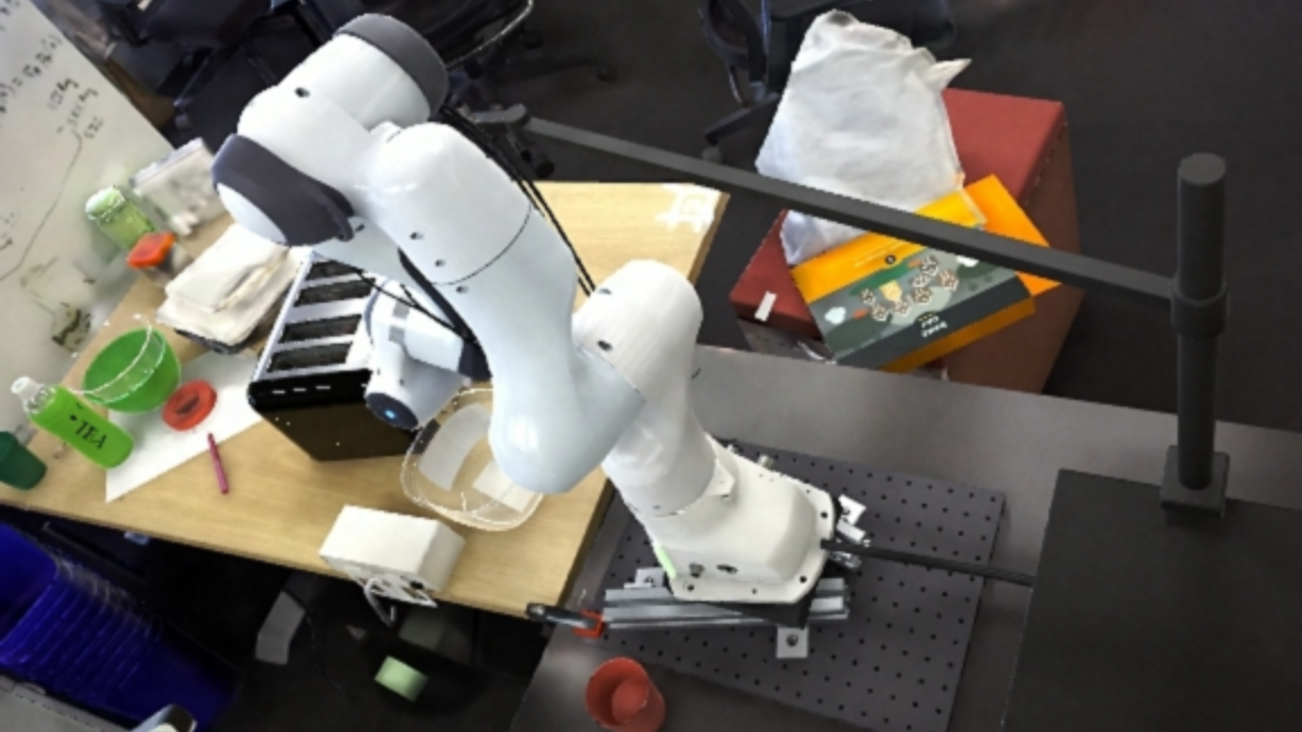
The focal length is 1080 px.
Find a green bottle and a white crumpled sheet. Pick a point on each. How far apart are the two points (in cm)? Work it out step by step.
Green bottle: at (84, 437), depth ≈ 171.3 cm
White crumpled sheet: at (871, 105), depth ≈ 174.6 cm
Offset across the image ≈ 135.9 cm
Depth offset = 174.6 − 171.3 = 3.3 cm
Distance = √(offset across the image² + depth offset²) = √(135.9² + 3.3²) = 135.9 cm
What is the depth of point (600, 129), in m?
3.150
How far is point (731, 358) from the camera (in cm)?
153.0
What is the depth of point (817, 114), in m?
1.755
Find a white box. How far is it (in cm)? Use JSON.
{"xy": [389, 556], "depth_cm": 141.9}
